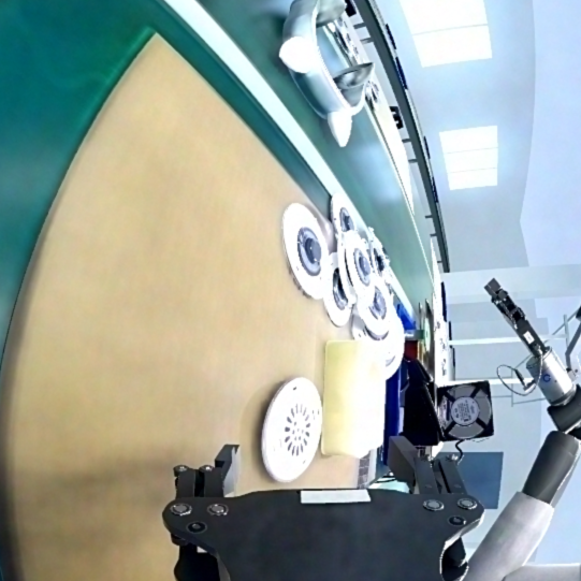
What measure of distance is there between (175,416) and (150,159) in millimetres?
141

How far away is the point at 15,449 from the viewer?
85mm

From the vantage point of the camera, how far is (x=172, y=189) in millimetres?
178

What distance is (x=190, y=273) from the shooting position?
0.186 m

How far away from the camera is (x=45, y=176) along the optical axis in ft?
0.372

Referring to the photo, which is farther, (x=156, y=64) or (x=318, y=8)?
(x=318, y=8)

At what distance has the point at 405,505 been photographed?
0.245 feet

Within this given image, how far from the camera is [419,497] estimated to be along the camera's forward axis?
0.255 feet

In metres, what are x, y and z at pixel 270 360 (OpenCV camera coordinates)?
(-0.016, 0.053, 0.248)

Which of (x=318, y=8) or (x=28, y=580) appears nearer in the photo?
(x=28, y=580)

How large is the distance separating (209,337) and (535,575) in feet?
1.736

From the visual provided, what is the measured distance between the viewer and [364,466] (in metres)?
0.424

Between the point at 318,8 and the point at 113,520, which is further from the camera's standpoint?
the point at 318,8

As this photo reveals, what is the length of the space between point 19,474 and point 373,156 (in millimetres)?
791

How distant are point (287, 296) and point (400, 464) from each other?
0.182m

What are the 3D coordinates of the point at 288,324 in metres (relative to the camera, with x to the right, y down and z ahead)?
(-0.002, 0.029, 0.279)

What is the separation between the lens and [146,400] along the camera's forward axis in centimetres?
14.7
